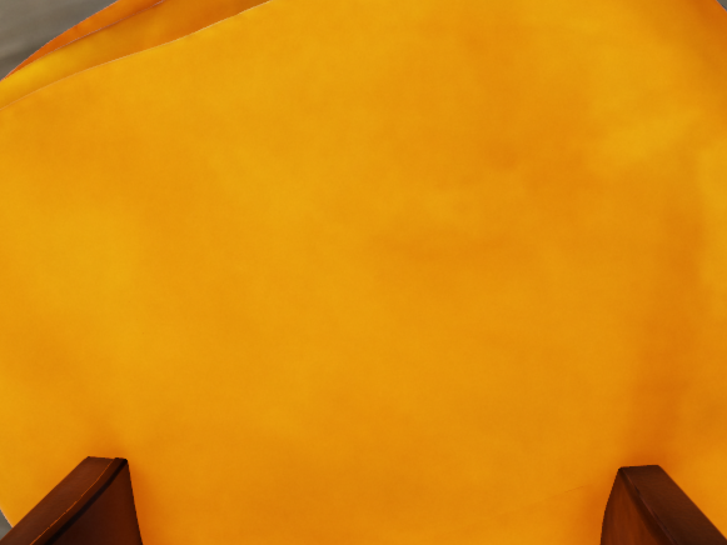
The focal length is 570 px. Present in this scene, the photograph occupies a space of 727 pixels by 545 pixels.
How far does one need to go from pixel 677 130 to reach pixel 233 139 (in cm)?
4.3

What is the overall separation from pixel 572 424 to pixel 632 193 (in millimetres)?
26

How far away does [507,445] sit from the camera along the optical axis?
5.9cm

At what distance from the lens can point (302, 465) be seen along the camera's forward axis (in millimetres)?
62

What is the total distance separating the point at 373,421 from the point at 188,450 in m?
0.023

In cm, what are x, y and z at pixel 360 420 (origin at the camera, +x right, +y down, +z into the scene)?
(0.0, 1.6, 6.0)

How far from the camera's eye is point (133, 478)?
0.065 metres

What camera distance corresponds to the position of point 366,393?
0.194ft

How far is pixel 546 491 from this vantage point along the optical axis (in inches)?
2.41

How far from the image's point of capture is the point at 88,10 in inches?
2.83

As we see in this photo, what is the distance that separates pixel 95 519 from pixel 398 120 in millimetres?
52

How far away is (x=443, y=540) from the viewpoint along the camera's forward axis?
6.3 cm

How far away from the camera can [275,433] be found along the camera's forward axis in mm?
61

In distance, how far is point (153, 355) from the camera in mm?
61

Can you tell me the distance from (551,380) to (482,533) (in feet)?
0.071

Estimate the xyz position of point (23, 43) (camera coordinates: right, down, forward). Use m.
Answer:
(-0.052, -0.036, 0.073)

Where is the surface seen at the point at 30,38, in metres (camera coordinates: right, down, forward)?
(-0.051, -0.037, 0.073)
